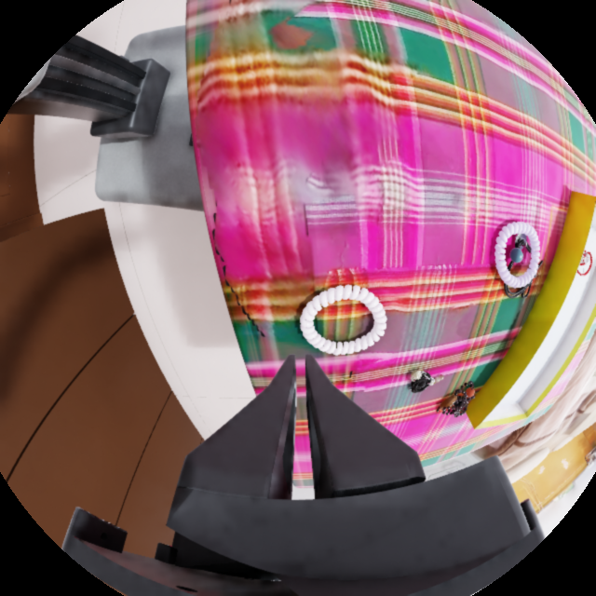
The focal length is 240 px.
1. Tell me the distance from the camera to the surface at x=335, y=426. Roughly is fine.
5 cm
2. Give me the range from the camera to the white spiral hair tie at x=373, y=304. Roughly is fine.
15 cm
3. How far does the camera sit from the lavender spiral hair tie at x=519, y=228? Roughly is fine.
12 cm
